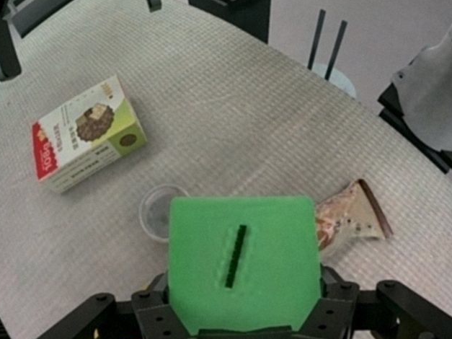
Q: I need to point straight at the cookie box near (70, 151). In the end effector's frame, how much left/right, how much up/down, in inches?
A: 8.3 inches to the left, then 3.3 inches up
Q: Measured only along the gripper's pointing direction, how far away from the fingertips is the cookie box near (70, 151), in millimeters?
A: 139 millimeters
